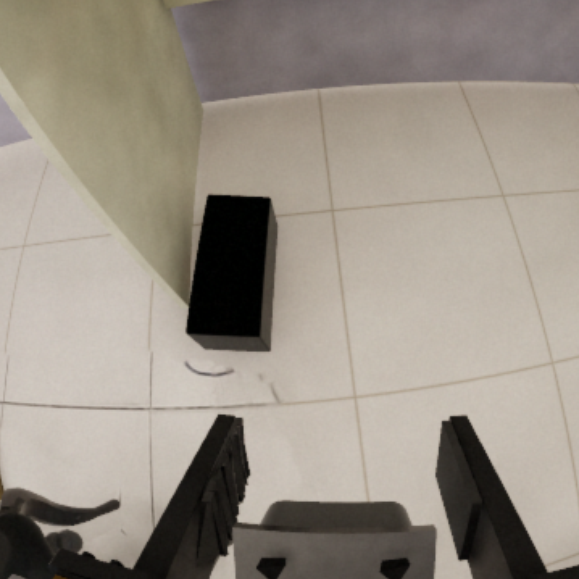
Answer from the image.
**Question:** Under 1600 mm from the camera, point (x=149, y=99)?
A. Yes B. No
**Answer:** A

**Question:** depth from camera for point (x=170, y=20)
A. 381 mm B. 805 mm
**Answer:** B

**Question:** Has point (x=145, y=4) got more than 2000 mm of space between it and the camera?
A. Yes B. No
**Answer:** B

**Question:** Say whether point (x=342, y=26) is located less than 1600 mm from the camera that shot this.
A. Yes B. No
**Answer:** A

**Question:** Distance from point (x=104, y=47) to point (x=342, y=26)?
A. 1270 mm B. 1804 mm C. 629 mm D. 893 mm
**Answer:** C

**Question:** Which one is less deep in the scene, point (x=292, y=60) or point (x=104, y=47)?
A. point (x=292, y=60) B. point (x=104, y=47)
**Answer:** B

